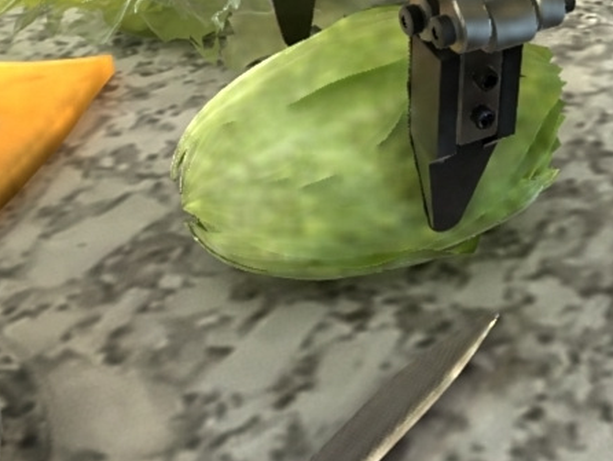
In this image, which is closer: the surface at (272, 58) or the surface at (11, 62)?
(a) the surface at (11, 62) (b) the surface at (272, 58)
b

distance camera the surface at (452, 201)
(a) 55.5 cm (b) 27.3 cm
b

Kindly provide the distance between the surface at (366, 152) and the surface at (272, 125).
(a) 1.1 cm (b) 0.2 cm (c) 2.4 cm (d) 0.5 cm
c

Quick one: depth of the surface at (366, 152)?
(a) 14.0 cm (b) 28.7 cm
b

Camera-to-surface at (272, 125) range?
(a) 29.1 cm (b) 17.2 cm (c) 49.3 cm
a

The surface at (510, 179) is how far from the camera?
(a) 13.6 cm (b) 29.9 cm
b

